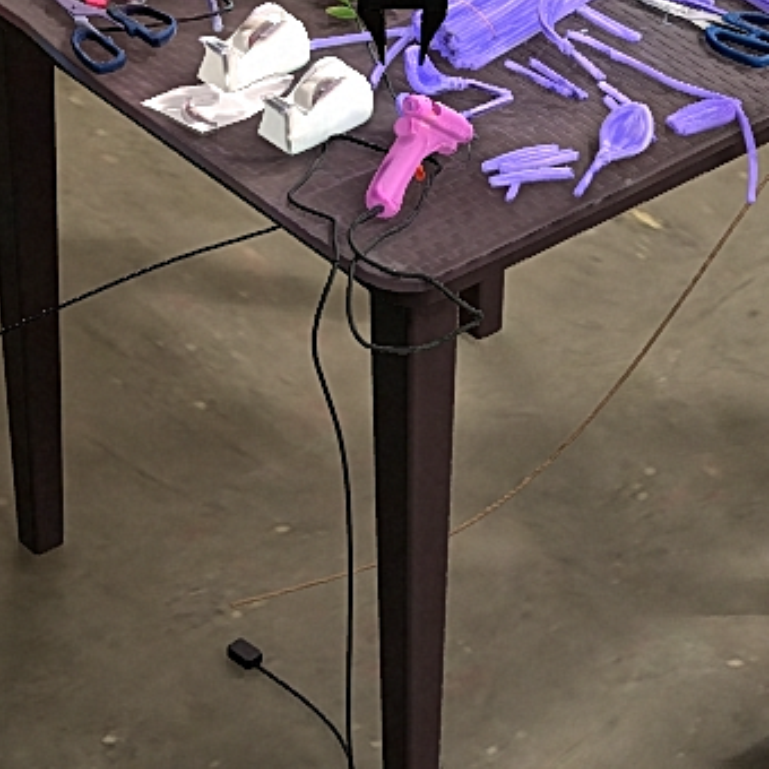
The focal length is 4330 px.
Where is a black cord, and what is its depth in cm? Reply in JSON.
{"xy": [236, 650], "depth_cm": 427.3}
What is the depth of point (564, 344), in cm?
469.9
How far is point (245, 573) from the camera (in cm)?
439.5
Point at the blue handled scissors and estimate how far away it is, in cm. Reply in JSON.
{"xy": [756, 39], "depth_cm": 386.3}
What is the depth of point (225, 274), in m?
4.835
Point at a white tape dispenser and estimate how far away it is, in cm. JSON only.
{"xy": [353, 96], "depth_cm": 378.0}
